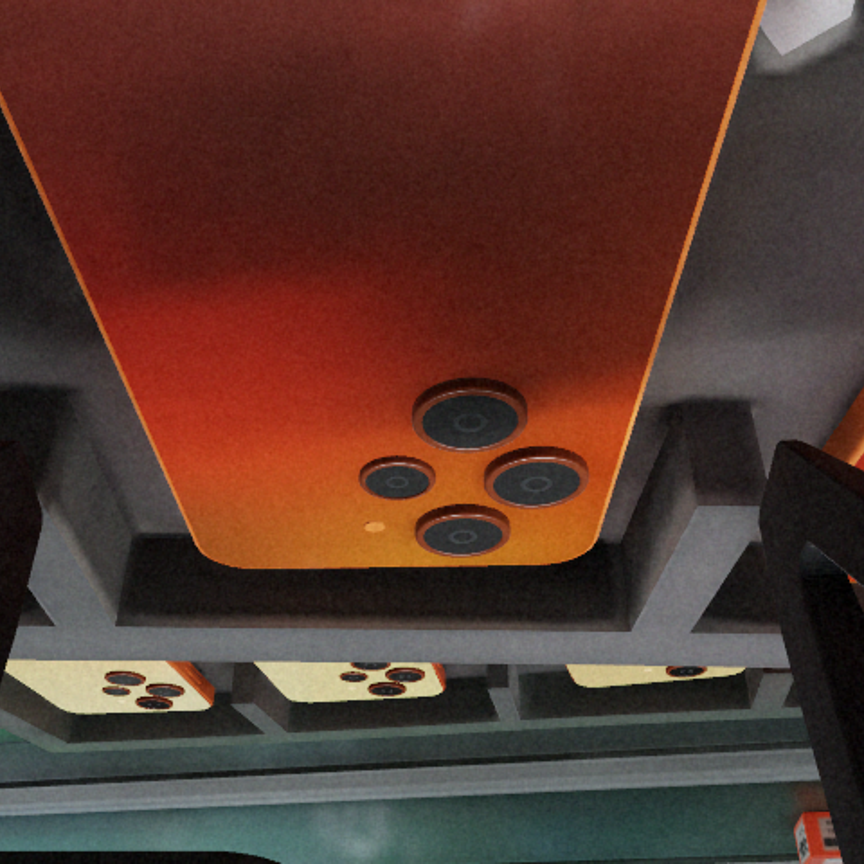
Is the gap between the fingertips and the spot at 366,578 smaller than 4.9 inches?
A) Yes
B) No
-> A
side-to-side offset of the spot at 616,692 from fingertips
A) left 3.6 inches
B) right 3.6 inches
-> B
How far forward along the gripper's pointing direction does the spot at 125,413 sit relative to the gripper's fingertips?
A) 0.8 inches
B) 1.3 inches
-> B
Left or right: where is the spot at 125,413 relative to the jaws?
A) left
B) right
-> A
